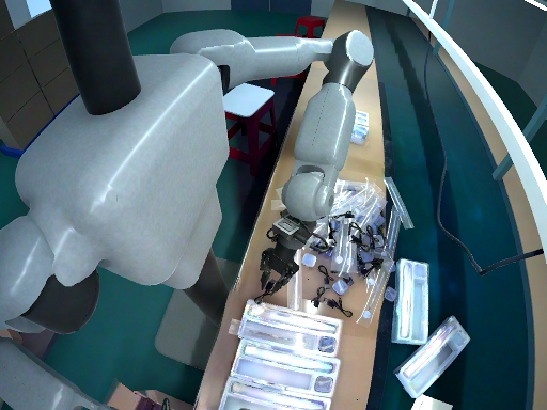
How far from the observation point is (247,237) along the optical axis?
67.44 inches

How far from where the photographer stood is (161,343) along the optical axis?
1077mm

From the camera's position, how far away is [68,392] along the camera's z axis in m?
0.238

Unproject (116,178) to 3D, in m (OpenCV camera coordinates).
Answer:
(-0.140, -0.023, 0.213)

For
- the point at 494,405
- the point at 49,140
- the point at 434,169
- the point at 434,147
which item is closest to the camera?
the point at 49,140

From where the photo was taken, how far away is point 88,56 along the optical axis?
0.596ft

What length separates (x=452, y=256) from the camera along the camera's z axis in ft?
2.657

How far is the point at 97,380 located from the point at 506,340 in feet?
6.515

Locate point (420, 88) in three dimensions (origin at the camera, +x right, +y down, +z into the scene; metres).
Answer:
(0.984, -0.784, 1.511)

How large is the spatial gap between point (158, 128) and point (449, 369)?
0.927m

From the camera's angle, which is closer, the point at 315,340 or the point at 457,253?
the point at 315,340

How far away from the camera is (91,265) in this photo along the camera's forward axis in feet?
0.757

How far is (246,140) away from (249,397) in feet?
6.551

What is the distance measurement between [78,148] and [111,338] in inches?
61.38

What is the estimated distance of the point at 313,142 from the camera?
51.1cm

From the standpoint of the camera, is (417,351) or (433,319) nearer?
(417,351)

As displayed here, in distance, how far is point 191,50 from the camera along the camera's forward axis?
0.379 metres
